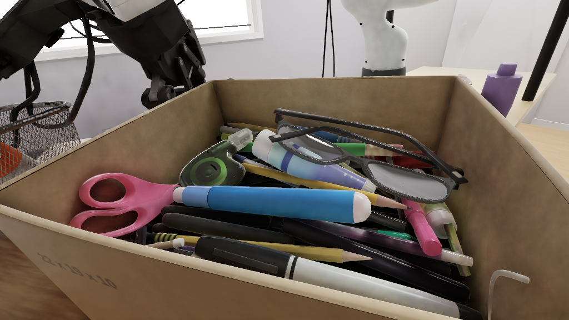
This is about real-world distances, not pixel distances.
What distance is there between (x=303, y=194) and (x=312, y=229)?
2.1cm

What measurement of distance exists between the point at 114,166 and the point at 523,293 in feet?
0.726

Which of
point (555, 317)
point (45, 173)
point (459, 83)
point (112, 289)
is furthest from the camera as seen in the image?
point (459, 83)

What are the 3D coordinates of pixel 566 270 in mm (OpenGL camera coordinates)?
(83, -32, -71)

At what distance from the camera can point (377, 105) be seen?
221mm

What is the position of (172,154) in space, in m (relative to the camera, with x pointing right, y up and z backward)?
(-0.098, 0.005, -0.214)

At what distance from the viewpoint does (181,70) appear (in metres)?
0.269

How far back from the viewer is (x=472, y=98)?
0.157 meters

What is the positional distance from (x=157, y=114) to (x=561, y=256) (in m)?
0.234

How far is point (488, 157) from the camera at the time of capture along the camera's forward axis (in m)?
0.130

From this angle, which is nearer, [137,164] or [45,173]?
[45,173]

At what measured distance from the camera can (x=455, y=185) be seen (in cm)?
16.4

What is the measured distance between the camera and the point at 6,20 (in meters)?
0.184

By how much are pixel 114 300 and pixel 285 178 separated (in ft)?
0.387

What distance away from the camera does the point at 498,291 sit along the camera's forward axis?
0.337 ft

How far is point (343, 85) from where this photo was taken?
22.2cm

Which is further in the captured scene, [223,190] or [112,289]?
[223,190]
